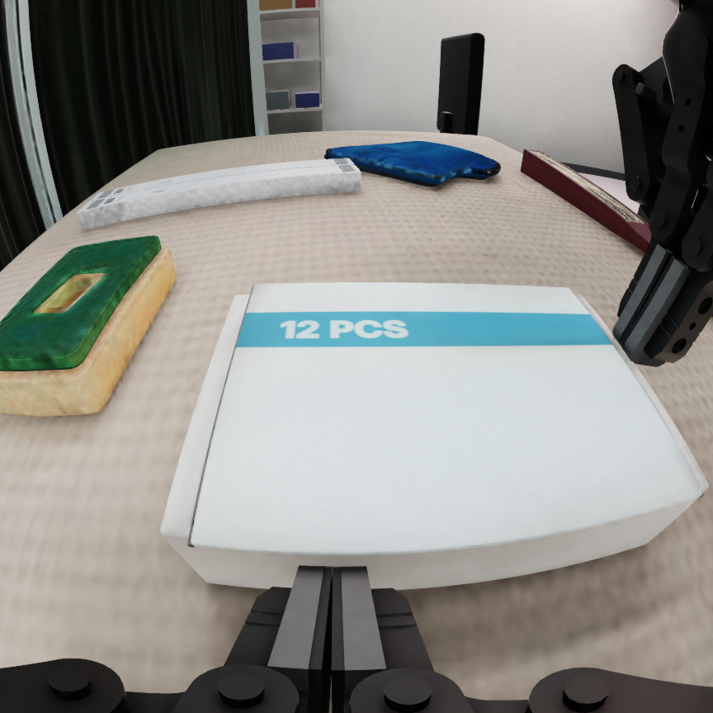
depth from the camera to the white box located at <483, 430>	9.0 cm
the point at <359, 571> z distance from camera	6.9 cm
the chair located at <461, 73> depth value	111.7 cm
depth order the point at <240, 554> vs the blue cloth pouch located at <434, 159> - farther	the blue cloth pouch located at <434, 159>
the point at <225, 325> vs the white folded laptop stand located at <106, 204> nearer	the point at <225, 325>
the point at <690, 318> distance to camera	9.1 cm
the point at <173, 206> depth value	30.3 cm
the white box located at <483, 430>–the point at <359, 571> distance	4.3 cm
